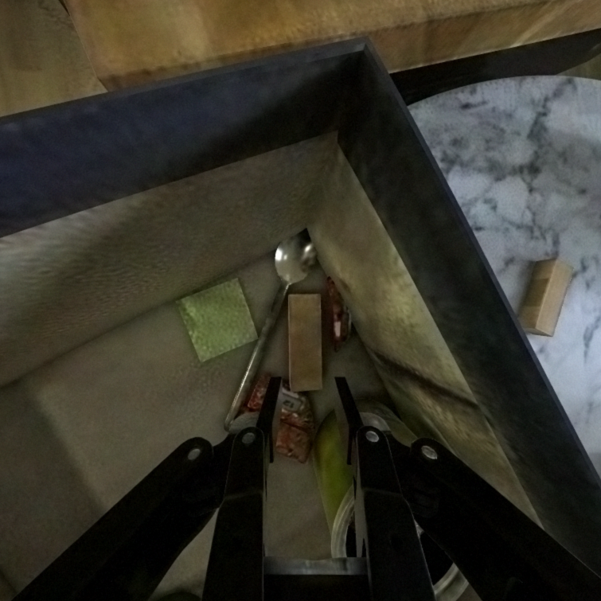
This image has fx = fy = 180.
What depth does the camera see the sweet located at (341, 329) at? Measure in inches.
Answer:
5.9
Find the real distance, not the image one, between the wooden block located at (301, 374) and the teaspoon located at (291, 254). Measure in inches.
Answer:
3.8
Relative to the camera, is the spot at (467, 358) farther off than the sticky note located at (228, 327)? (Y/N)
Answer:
N.
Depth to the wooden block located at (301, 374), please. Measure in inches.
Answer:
5.5
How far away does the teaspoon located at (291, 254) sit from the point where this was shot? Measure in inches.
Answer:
6.0
